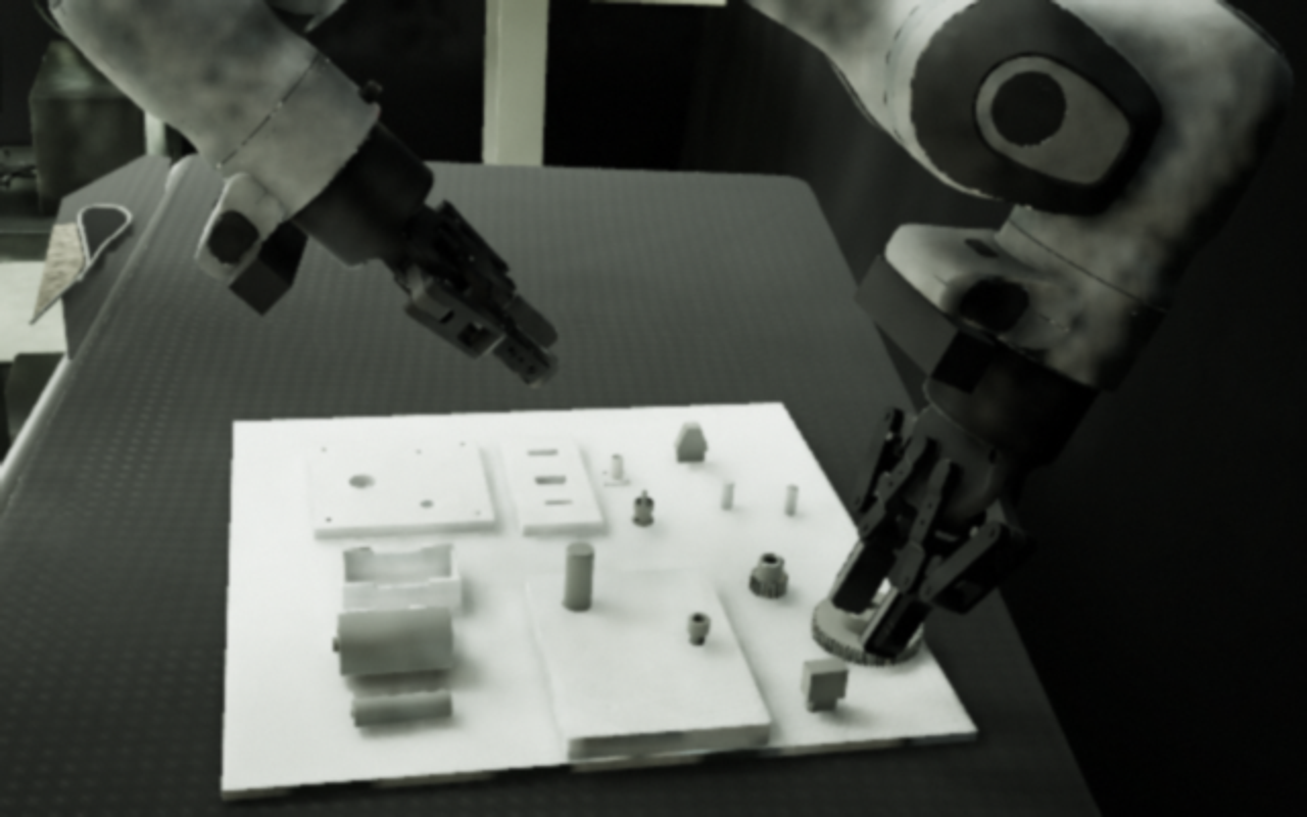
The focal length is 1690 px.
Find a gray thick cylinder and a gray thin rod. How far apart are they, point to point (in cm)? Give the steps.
Gray thick cylinder: pixel (380, 644), depth ≈ 87.8 cm
Gray thin rod: pixel (403, 703), depth ≈ 85.3 cm
Offset across the image ≈ 3.1 cm
Depth offset = 87.8 − 85.3 = 2.5 cm
Total distance = √(offset across the image² + depth offset²) = √(3.1² + 2.5²) = 4.0 cm
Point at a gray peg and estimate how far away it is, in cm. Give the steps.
Position in the image: (576, 564)
Edge pixels: (576, 612), (580, 543)
Apparent size = √((580 − 576)² + (612 − 543)²) = 69 px
Actual size ≈ 3.9 cm
Distance = focal length × actual size ÷ apparent size = 1690 × 3.9 ÷ 69 = 95.5 cm
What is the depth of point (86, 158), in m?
2.383
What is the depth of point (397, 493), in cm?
105.1
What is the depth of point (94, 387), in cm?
118.5
